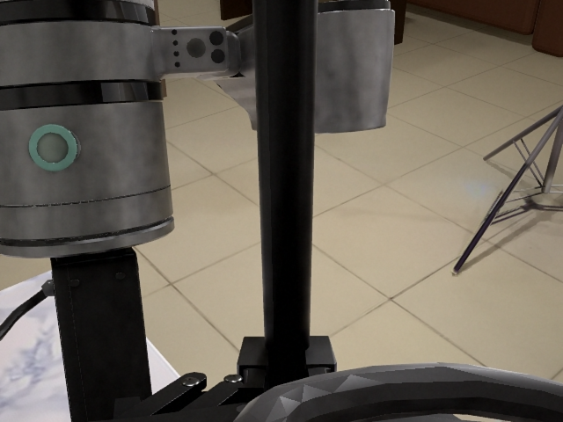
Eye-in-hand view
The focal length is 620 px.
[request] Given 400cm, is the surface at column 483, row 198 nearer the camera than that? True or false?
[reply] true
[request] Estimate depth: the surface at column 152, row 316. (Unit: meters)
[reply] roughly 1.538m
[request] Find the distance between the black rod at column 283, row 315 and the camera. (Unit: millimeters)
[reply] roughly 153mm
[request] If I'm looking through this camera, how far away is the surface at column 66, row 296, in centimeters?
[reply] roughly 18.3cm
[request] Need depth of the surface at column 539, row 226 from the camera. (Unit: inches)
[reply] roughly 73.1in
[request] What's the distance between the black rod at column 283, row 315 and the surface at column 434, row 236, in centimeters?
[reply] roughly 171.9cm
